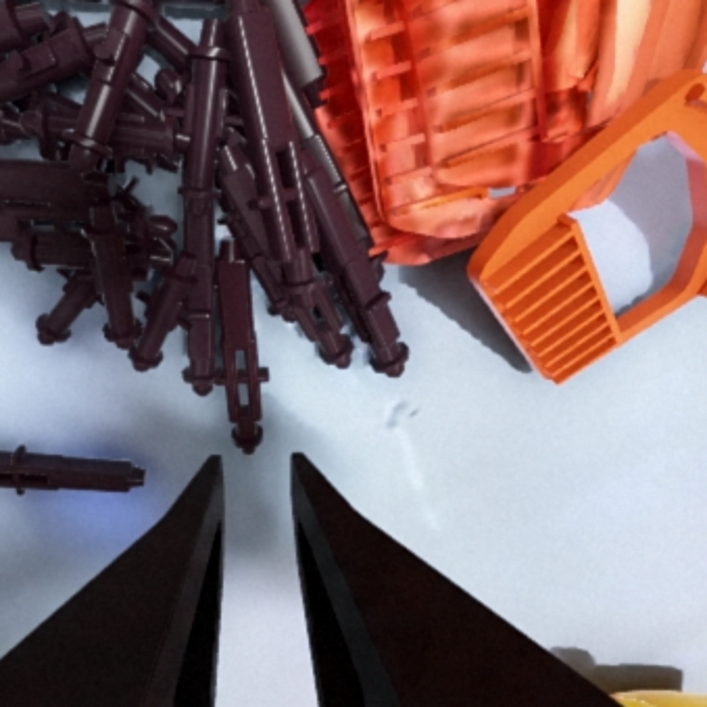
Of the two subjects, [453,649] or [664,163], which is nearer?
[453,649]

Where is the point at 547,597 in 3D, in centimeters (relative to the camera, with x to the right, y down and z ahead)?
(6.3, 8.9, 19.7)

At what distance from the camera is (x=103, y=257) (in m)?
0.08

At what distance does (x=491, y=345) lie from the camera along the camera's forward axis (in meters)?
0.14

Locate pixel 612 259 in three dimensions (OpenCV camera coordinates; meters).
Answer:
(0.061, -0.026, 0.136)

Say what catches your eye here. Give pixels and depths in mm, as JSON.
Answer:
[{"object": "brown plastic pin", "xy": [242, 338], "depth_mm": 112}]

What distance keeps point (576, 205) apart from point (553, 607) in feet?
0.53

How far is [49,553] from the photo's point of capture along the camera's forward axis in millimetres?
137

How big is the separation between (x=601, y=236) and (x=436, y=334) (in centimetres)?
4.6

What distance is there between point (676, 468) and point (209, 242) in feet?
0.54

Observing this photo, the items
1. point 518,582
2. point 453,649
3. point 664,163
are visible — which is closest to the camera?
point 453,649

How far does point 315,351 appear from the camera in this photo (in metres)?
0.13

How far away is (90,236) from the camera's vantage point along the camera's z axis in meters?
0.08

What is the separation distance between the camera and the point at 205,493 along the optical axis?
0.08 m

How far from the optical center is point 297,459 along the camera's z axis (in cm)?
10.3

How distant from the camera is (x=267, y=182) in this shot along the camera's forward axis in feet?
0.29

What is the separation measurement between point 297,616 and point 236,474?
0.240 ft

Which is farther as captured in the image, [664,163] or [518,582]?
[518,582]
